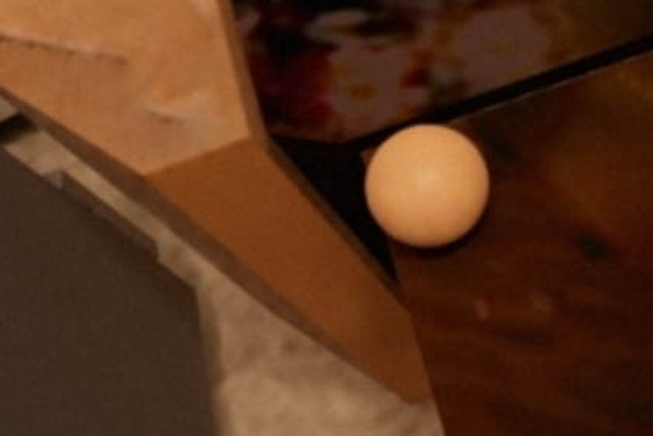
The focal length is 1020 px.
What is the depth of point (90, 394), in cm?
67.5
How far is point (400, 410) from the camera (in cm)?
86.2
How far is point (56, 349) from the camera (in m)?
0.654
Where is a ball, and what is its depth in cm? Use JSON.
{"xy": [424, 196], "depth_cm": 37.6}
